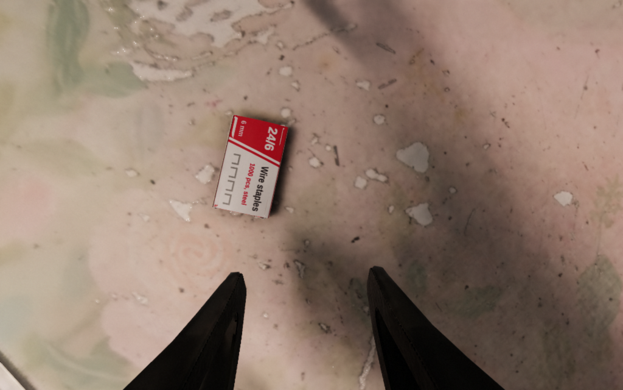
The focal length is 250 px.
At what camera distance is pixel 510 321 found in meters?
0.156

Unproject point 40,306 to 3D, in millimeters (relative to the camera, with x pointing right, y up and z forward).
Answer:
(-149, -61, 140)

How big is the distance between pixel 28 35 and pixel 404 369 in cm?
24.9

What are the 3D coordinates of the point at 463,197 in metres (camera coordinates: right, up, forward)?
(0.094, -0.001, 0.157)

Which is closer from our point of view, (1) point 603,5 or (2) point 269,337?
(2) point 269,337

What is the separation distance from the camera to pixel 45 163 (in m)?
0.142

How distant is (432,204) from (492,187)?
4.0 cm

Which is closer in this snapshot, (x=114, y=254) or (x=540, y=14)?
(x=114, y=254)

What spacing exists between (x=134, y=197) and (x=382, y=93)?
0.159 meters

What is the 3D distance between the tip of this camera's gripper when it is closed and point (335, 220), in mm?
56

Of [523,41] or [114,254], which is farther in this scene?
[523,41]

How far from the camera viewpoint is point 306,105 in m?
0.153

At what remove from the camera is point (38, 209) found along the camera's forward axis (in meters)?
0.141

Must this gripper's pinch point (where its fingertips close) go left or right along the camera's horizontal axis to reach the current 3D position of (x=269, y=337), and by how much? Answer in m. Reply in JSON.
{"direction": "left", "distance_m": 0.022}

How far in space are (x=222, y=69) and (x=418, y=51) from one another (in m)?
0.121

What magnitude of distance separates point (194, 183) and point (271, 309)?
3.36 inches

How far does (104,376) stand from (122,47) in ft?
0.611

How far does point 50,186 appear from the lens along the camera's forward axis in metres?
0.142

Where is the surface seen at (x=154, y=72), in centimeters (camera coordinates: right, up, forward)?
(-9.1, 7.2, 14.8)

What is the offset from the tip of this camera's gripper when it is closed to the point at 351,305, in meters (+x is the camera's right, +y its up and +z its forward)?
(0.027, -0.032, 0.049)

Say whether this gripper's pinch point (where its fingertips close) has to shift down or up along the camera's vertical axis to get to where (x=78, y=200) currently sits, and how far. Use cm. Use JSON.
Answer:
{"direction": "up", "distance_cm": 3.1}

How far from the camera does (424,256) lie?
0.154 m

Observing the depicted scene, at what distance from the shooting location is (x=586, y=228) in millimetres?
161

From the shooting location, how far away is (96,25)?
147 millimetres

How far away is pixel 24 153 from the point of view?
142 mm
